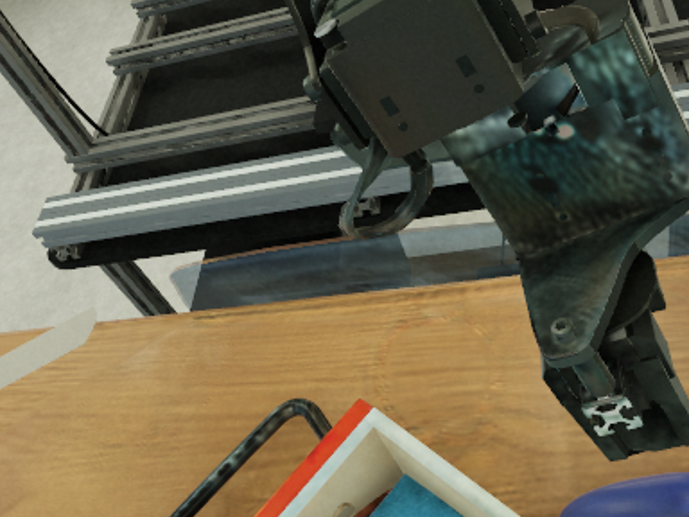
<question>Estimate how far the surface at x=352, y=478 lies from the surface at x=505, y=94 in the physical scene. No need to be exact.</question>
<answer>As the crow flies, the surface at x=505, y=94 to the surface at x=352, y=478 is 8 inches.</answer>
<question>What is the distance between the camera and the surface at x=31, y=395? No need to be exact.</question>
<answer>Measured from the camera, the surface at x=31, y=395 is 19 inches away.</answer>
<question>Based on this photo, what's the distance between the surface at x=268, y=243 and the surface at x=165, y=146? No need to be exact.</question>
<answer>The vector from the surface at x=268, y=243 to the surface at x=165, y=146 has a length of 8 inches.</answer>
